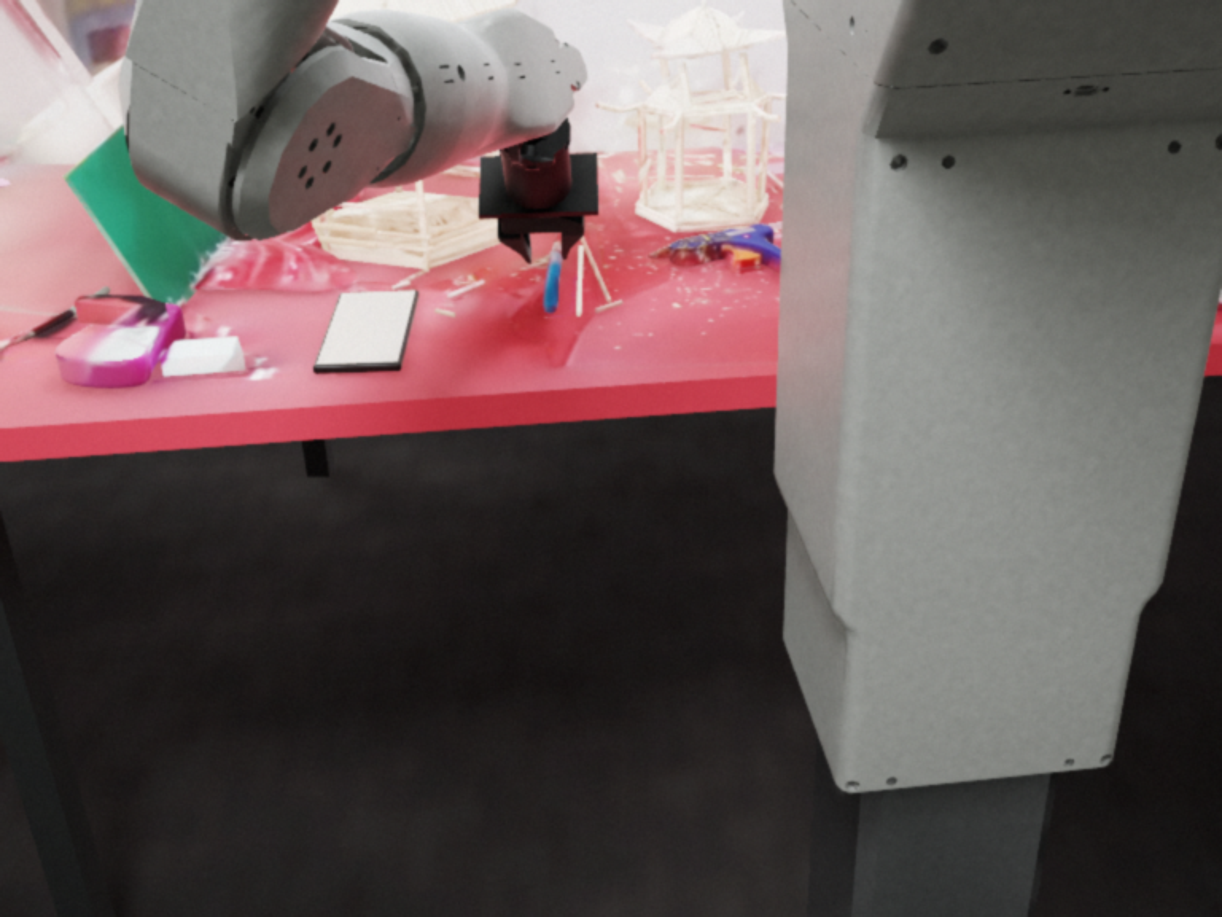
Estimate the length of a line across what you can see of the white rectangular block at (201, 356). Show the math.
Physical size ≈ 6.7 cm
Endpoints: (161, 359), (243, 353)
Size in the image = √((243 − 161)² + (359 − 353)²) = 82 px
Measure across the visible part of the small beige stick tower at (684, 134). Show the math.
Physical size ≈ 22.0 cm
Endpoints: (669, 228), (706, 4)
Size in the image = √((706 − 669)² + (228 − 4)²) = 227 px
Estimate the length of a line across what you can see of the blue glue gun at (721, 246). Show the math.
Physical size ≈ 10.1 cm
Endpoints: (670, 246), (776, 246)
Size in the image = 776 − 670 = 106 px
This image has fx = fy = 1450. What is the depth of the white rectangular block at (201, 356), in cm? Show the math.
Distance from the camera = focal length × physical size ÷ size in the image = 1450 × 6.7 ÷ 82 = 118.5 cm
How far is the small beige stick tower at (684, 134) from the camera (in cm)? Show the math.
Distance from the camera = focal length × physical size ÷ size in the image = 1450 × 22.0 ÷ 227 = 140.5 cm
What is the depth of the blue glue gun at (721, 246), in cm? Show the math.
Distance from the camera = focal length × physical size ÷ size in the image = 1450 × 10.1 ÷ 106 = 138.2 cm
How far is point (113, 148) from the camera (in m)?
1.325
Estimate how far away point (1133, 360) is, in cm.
70.6
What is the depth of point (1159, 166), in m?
0.657
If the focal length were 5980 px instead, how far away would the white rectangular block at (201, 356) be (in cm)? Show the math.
Distance from the camera = focal length × physical size ÷ size in the image = 5980 × 6.7 ÷ 82 = 488.6 cm
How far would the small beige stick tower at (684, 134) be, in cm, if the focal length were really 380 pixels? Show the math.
Distance from the camera = focal length × physical size ÷ size in the image = 380 × 22.0 ÷ 227 = 36.8 cm
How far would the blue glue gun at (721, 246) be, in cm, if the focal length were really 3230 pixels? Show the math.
Distance from the camera = focal length × physical size ÷ size in the image = 3230 × 10.1 ÷ 106 = 307.8 cm
